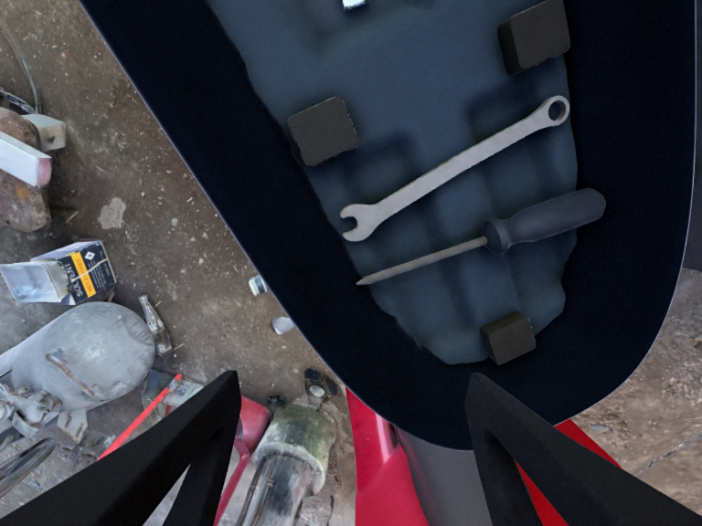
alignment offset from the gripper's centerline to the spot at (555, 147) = right by 5 inches, then up by 2 inches
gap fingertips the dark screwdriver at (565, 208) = 7 inches
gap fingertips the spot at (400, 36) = 7 inches
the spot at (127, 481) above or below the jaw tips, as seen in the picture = below
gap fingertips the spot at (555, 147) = 7 inches
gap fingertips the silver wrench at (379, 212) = 4 inches
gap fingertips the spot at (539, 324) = 7 inches
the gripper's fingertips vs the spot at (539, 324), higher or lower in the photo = lower
